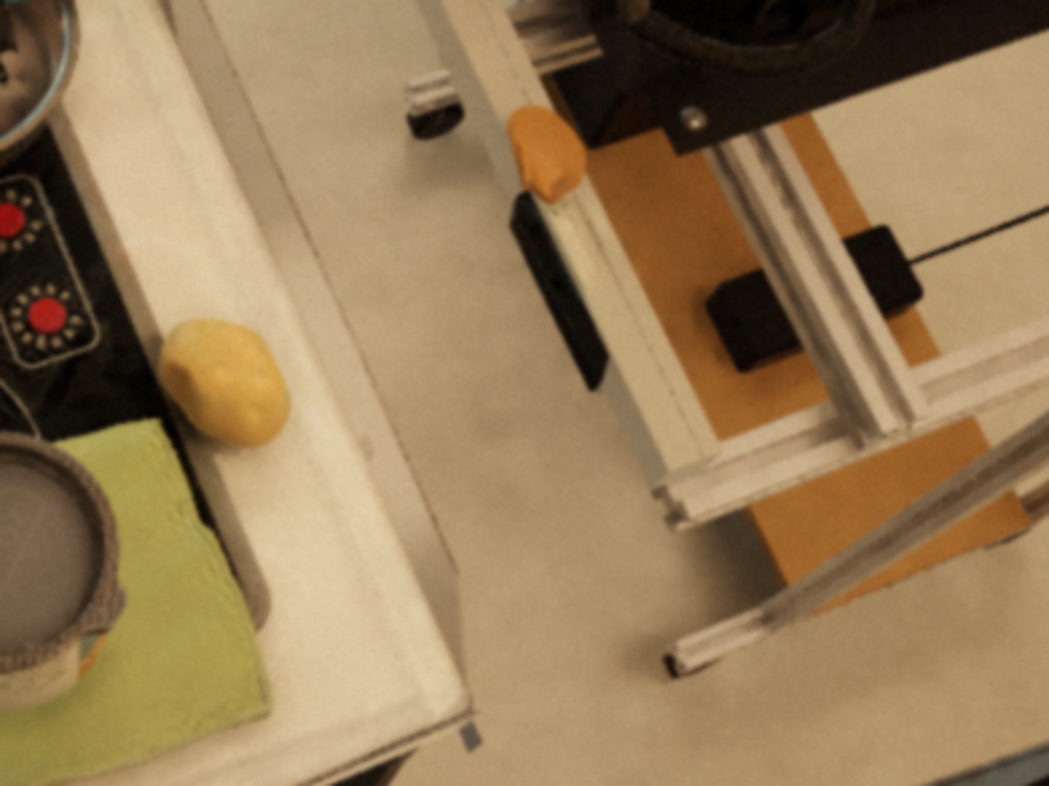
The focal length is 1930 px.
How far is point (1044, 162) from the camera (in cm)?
152.3
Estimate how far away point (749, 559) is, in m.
1.377
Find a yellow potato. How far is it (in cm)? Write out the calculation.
Pixel: (215, 358)
Edges: (180, 322), (274, 439)
Size in pixels = sqrt((274 - 180)^2 + (439 - 322)^2) = 150 px
True size: about 4.8 cm
Distance from the camera = focal length * true size / size in pixels = 1930 * 4.8 / 150 = 61.8 cm
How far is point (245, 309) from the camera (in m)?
0.649
